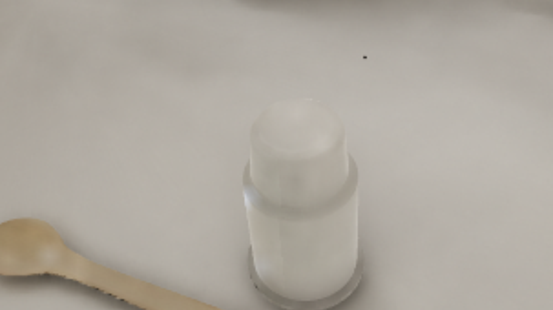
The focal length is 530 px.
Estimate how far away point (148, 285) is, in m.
0.20
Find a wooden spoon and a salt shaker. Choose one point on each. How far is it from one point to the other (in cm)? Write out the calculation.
Wooden spoon: at (22, 237), depth: about 22.5 cm
Salt shaker: at (318, 259), depth: about 16.9 cm
Offset across the image: about 11.7 cm
Depth offset = 22.5 - 16.9 = 5.6 cm
Straight-line distance = sqrt(offset across the image^2 + depth offset^2) = sqrt(11.7^2 + 5.6^2) = 13.0 cm
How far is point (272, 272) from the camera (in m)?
0.18
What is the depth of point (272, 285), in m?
0.19
